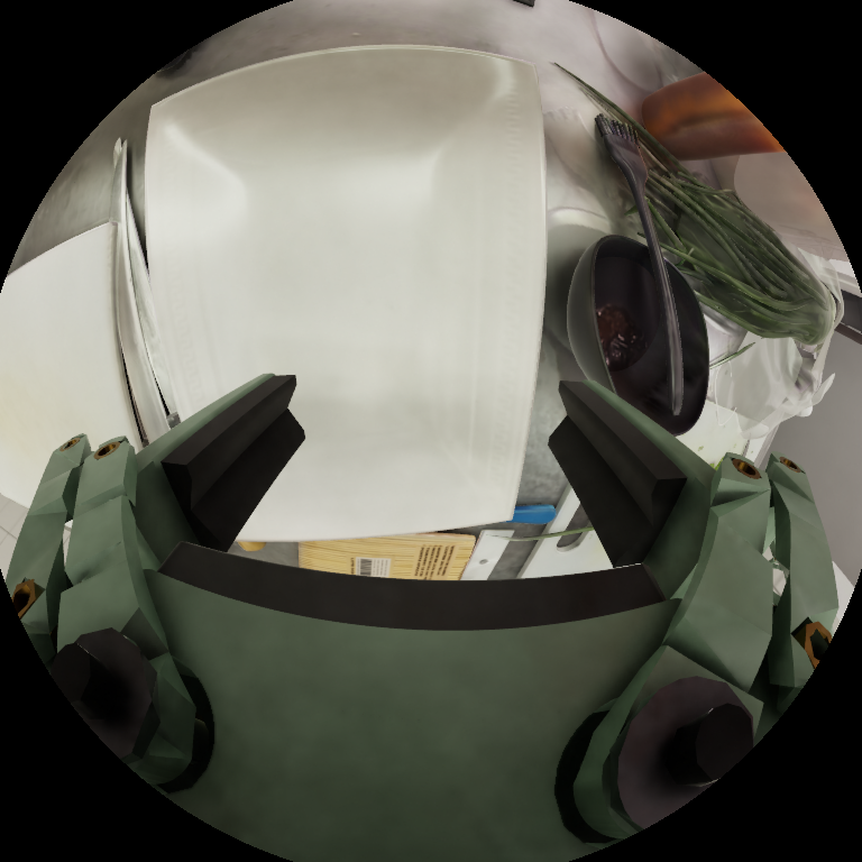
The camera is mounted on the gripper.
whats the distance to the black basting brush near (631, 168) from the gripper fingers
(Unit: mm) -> 192
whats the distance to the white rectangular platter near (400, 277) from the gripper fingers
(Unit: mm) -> 85
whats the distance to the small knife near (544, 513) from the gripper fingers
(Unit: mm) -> 195
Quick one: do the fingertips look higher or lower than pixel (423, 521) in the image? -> higher
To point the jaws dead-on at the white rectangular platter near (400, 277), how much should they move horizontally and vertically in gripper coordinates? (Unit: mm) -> 17 to the left / 39 up
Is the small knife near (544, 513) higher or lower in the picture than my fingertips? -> lower
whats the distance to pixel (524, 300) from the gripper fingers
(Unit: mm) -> 86
